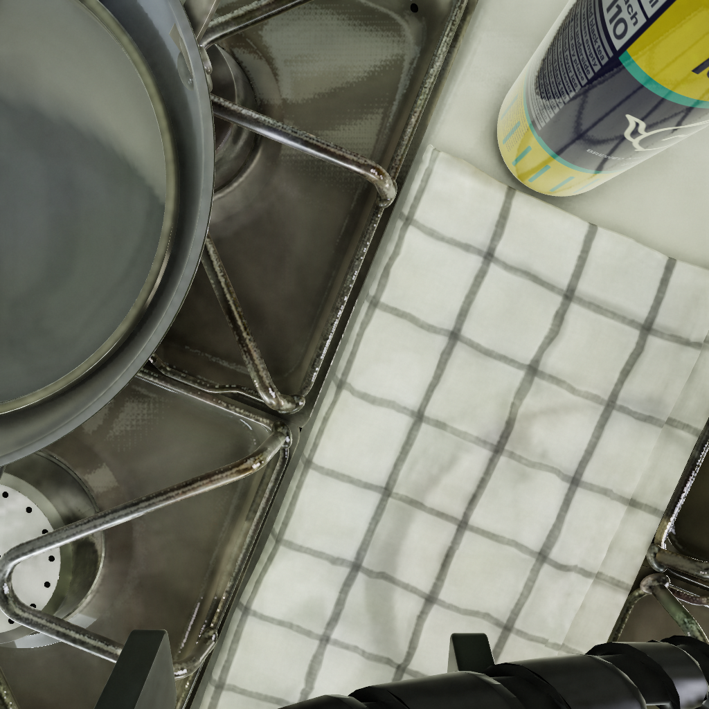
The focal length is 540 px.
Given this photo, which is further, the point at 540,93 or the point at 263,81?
the point at 263,81

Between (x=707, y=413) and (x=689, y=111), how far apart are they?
157mm

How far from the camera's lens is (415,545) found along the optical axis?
24.8cm

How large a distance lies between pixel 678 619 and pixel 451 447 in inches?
4.63

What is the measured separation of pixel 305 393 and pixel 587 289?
0.13 meters

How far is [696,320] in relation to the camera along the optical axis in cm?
24.1

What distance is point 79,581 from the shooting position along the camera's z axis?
25.8cm

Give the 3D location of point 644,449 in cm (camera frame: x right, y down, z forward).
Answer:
(13.1, 4.3, 24.4)

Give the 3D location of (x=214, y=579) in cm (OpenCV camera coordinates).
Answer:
(-7.0, 11.3, 27.1)

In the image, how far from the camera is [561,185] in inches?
8.48

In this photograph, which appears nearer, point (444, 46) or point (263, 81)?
point (444, 46)

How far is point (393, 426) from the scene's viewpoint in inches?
9.62

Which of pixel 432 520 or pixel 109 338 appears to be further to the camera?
pixel 432 520

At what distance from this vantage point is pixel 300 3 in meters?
0.20

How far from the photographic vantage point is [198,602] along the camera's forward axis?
0.910ft

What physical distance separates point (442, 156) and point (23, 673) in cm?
33.3

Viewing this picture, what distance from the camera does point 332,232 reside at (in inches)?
10.42
